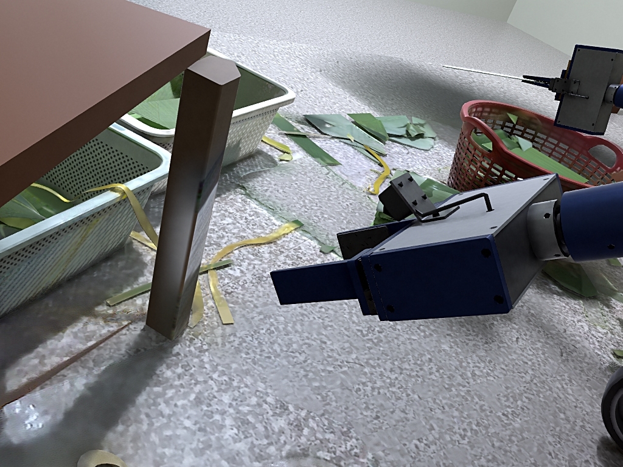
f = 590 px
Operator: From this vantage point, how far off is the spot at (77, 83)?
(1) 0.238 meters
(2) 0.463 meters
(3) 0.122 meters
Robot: 2
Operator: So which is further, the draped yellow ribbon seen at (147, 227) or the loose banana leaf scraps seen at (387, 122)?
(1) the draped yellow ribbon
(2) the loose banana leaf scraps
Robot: 2
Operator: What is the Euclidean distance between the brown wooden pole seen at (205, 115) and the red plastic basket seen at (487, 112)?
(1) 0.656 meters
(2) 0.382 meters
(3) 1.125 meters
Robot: 3
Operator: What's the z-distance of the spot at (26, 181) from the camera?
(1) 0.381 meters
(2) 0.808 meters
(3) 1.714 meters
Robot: 1
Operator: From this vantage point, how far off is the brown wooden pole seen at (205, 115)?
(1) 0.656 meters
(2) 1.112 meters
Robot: 1
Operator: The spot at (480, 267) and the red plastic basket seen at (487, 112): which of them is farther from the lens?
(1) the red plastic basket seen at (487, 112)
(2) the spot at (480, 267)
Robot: 1
